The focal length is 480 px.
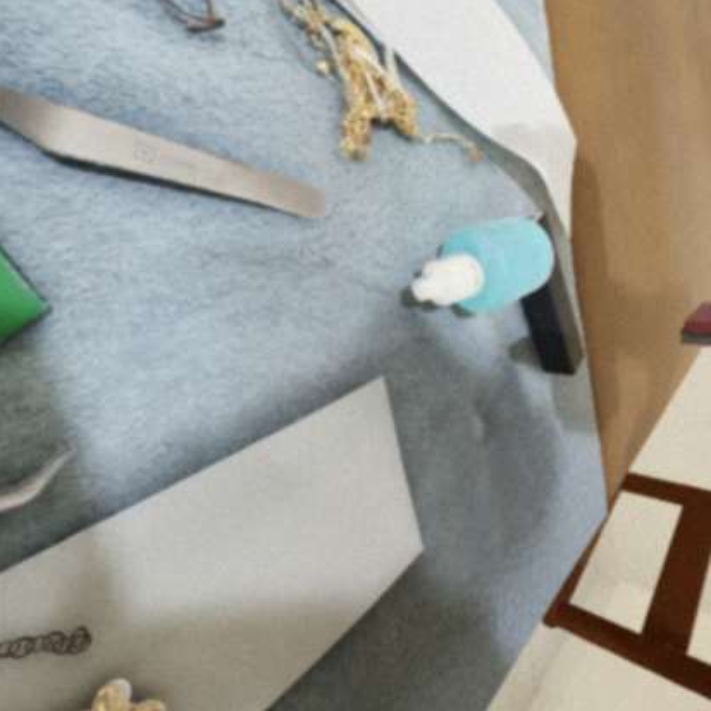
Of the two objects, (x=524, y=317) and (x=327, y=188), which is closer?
(x=327, y=188)

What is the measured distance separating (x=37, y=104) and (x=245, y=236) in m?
0.06

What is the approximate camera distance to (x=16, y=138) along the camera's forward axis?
0.11 meters

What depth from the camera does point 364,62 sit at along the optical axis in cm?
15.9

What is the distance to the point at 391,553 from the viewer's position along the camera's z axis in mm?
186

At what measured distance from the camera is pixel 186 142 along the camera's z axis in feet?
0.43

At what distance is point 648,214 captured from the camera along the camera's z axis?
1.296 feet

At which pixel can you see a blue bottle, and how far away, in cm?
[527, 245], 18.0 cm

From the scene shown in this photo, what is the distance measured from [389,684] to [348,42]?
9.22 inches

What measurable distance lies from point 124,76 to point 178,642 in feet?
0.46

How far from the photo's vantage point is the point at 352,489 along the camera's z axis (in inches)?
6.79

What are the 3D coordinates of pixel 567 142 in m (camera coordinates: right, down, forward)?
(0.132, -0.132, 0.266)

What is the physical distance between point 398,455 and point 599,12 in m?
0.35

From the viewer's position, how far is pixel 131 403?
0.415ft

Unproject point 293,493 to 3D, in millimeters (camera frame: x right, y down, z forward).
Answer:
(-16, 40, 156)

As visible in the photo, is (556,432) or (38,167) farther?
(556,432)

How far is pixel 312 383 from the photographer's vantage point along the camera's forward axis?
161 millimetres

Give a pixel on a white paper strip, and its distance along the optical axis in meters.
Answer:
(489, 76), 0.200 meters

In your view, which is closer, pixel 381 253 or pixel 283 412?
pixel 283 412
